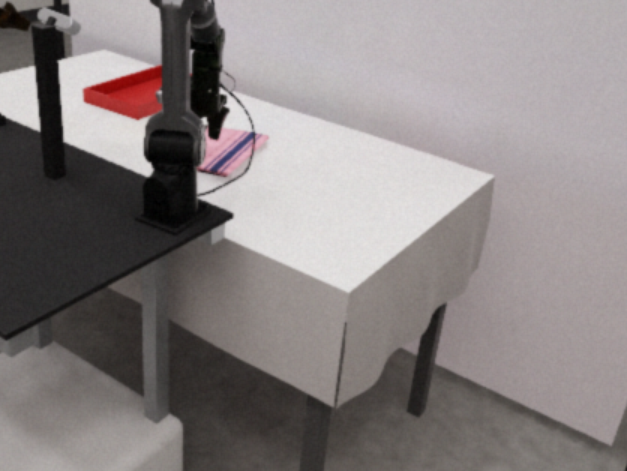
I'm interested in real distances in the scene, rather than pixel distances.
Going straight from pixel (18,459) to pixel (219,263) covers 1.9 ft.
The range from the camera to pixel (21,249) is 3.9 ft.
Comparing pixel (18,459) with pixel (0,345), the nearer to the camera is pixel (0,345).
